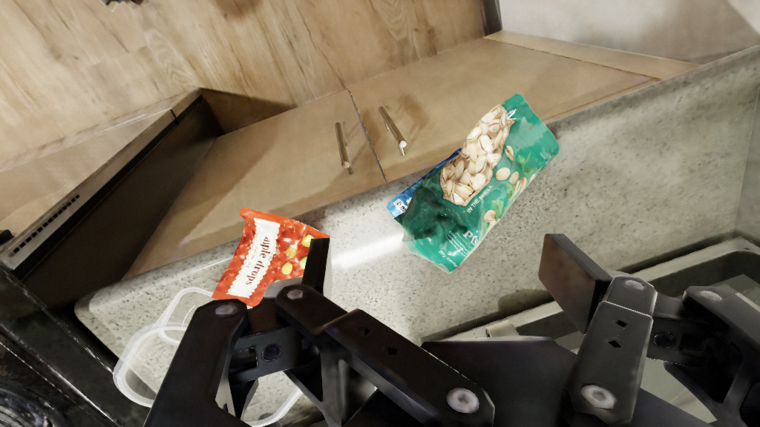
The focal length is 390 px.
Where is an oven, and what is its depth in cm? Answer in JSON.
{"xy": [51, 187], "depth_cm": 60.3}
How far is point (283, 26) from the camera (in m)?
1.12
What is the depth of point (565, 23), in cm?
81.4
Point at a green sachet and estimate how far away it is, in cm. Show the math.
Pixel: (453, 232)
Edge pixels: (412, 253), (538, 117)
Apparent size = √((538 - 412)² + (253 - 117)²) = 185 px
Real size ≈ 19.3 cm
Distance from the camera = focal length × real size / apparent size = 390 × 19.3 / 185 = 40.7 cm
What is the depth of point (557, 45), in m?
0.82
